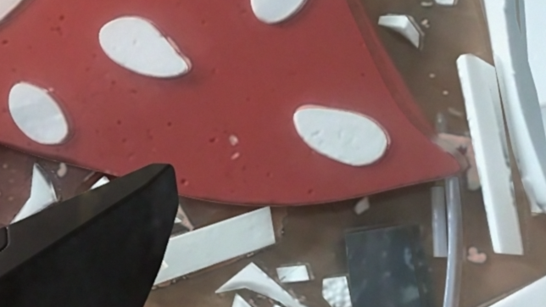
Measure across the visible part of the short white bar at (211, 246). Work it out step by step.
True span ≈ 2.3 cm
Edge pixels: (205, 227), (217, 262)
Span in pixels = √((217 − 205)² + (262 − 227)²) = 37 px
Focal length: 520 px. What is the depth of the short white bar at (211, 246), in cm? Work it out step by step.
Depth = focal length × true span ÷ span in pixels = 520 × 2.3 ÷ 37 = 32.3 cm
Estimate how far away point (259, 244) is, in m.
0.324
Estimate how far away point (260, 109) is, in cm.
33.0
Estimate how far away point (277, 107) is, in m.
0.331
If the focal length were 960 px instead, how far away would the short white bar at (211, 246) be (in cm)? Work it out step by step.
Depth = focal length × true span ÷ span in pixels = 960 × 2.3 ÷ 37 = 59.7 cm
